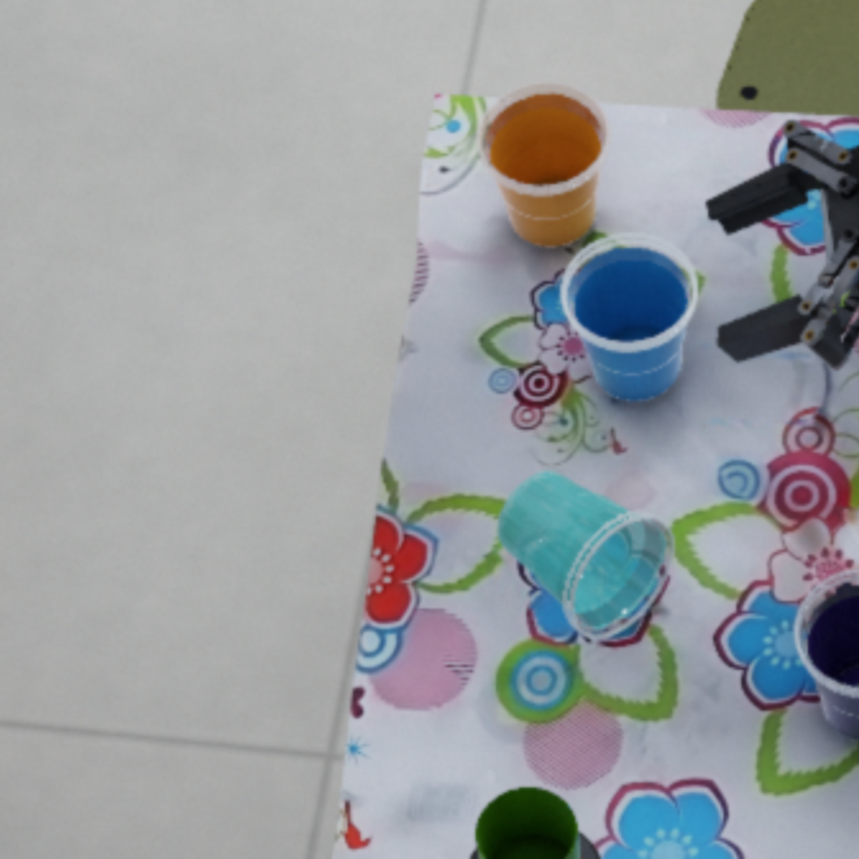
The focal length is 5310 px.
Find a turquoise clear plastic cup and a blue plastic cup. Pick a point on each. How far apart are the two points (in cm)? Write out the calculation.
Turquoise clear plastic cup: at (556, 515), depth ≈ 294.9 cm
Blue plastic cup: at (637, 282), depth ≈ 306.5 cm
Gap across the image ≈ 13.4 cm
Depth gap = 306.5 − 294.9 = 11.6 cm
Total distance = √(gap across the image² + depth gap²) = √(13.4² + 11.6²) = 17.7 cm
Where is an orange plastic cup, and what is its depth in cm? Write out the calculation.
Position in the image: (535, 167)
Edge pixels: (520, 87), (587, 231)
Size in the image = √((587 − 520)² + (231 − 87)²) = 159 px
Physical size ≈ 9.7 cm
Depth = focal length × physical size / size in the image = 5310 × 9.7 / 159 = 323.9 cm
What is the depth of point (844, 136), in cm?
316.8
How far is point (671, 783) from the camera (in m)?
2.914
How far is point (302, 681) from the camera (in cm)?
381.3
